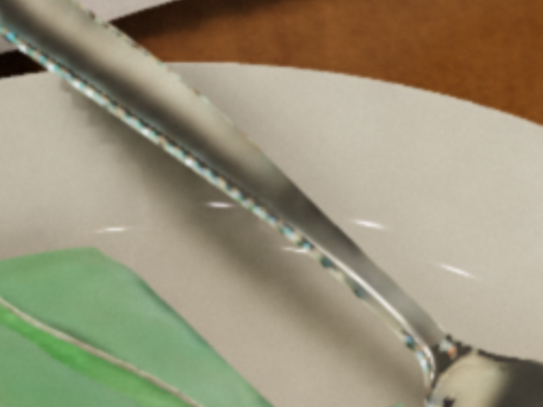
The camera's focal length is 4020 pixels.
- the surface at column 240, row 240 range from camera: 0.692 m
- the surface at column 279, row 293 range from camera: 0.685 m
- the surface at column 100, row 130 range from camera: 0.693 m
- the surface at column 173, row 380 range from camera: 0.626 m
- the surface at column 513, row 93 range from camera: 0.746 m
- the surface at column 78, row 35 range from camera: 0.696 m
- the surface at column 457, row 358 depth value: 0.649 m
